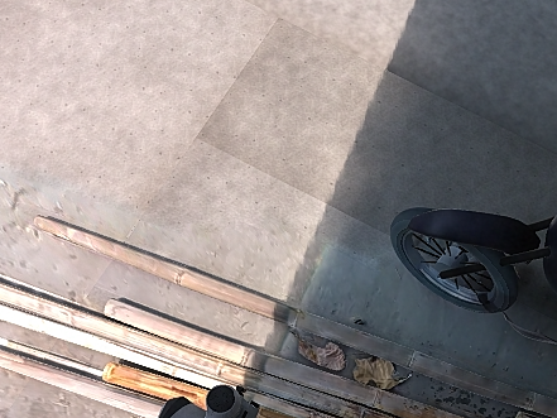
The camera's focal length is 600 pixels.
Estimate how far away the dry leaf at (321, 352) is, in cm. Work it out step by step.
Physical size ≈ 19.2 cm
Endpoints: (298, 346), (347, 360)
Apparent size = √((347 − 298)² + (360 − 346)²) = 51 px
Distance = focal length × physical size / apparent size = 600 × 19.2 / 51 = 225.9 cm
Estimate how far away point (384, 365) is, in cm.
230.3
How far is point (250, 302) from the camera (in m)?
2.27
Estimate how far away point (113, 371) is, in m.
2.15
